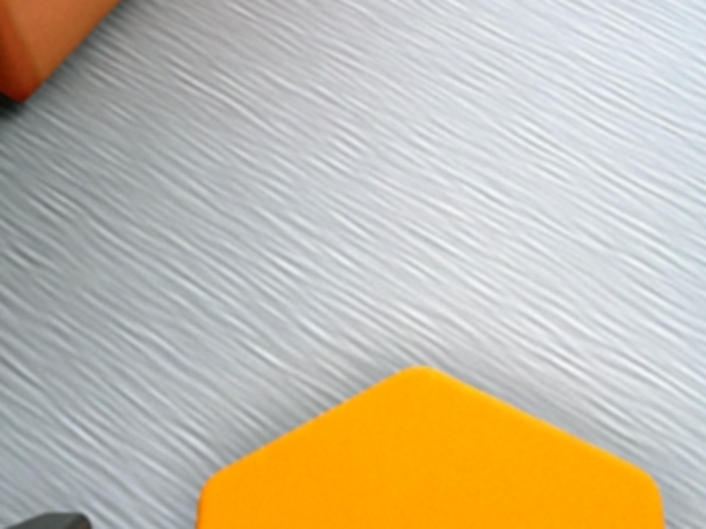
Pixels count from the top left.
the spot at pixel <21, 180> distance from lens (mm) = 157
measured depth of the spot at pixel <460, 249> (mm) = 150
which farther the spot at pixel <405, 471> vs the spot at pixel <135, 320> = spot at pixel <135, 320>
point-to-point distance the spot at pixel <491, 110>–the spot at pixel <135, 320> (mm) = 56
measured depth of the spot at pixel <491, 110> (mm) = 161
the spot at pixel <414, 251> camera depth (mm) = 150
